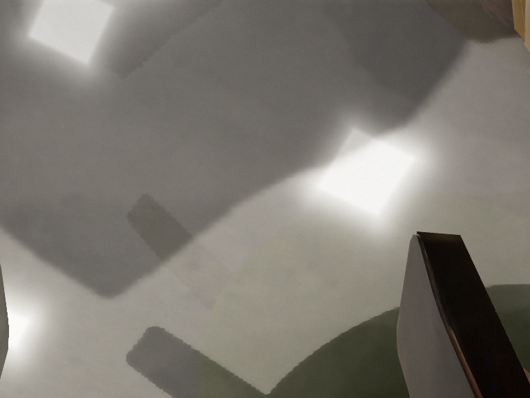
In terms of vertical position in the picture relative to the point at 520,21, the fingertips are further down.
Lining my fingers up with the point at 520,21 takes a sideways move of 7 cm to the right.
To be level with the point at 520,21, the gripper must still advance 8 cm.
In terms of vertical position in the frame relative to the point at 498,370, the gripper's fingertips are further up.
